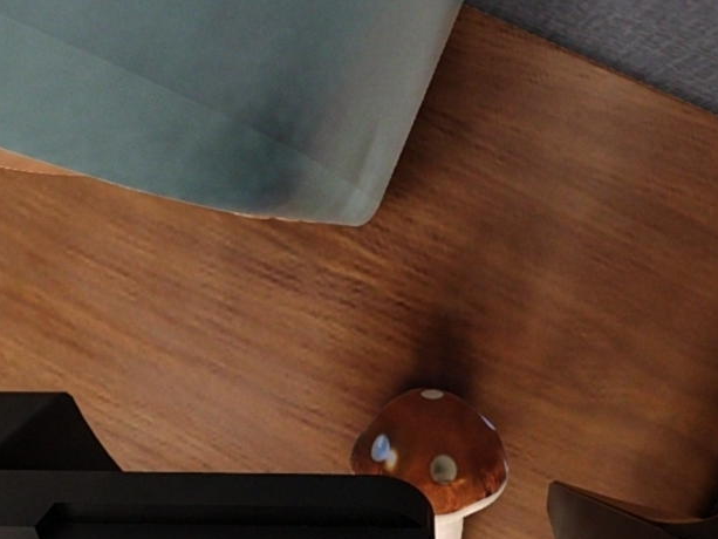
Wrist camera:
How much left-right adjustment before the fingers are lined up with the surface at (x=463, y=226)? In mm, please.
Estimate: 13 mm to the right.
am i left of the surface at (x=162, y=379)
Nope
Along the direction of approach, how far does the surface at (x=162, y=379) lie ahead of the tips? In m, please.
The surface at (x=162, y=379): 0.047 m.
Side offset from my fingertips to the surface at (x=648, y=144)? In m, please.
From here, 0.086 m to the right.
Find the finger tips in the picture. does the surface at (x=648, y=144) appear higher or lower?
In the picture, the surface at (x=648, y=144) appears higher than the finger tips.
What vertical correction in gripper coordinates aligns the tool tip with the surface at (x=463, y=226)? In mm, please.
Shift 67 mm up.
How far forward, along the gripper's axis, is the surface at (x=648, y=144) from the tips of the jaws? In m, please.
Close to 0.078 m.
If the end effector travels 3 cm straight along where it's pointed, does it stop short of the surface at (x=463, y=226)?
Yep
